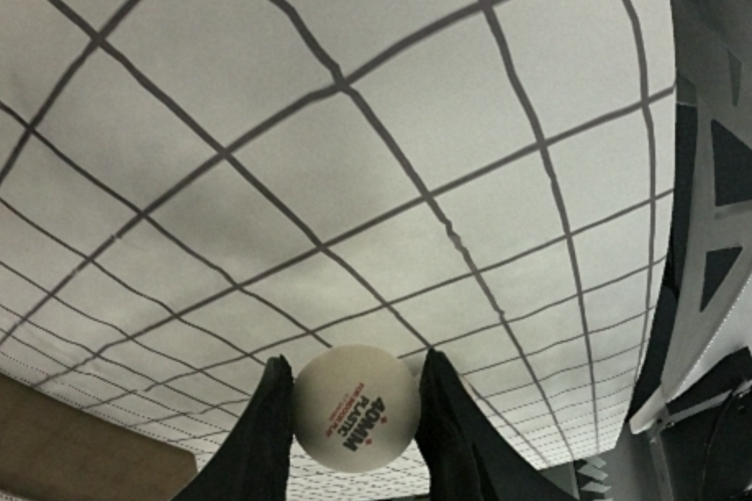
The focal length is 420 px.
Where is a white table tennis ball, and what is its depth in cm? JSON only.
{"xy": [357, 397], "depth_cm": 10.7}
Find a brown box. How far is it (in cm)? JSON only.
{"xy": [9, 428], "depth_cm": 23.3}
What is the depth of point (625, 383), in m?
0.279
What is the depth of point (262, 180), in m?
0.122
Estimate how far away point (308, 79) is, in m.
0.096
